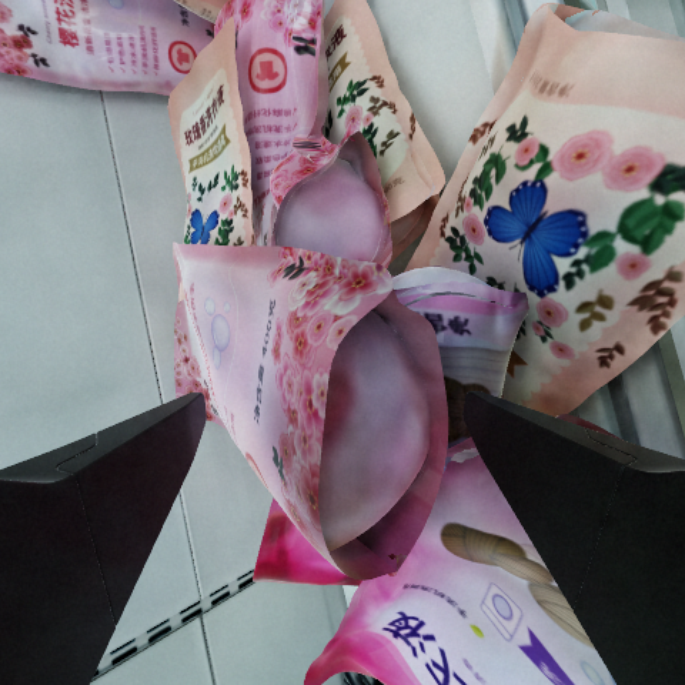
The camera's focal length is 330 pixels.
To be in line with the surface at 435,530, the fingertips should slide four centimetres right.
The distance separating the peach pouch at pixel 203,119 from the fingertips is twenty-three centimetres.
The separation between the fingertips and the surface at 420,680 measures eighteen centimetres.
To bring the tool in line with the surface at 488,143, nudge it right.
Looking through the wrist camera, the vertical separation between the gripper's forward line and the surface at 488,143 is nine centimetres up.
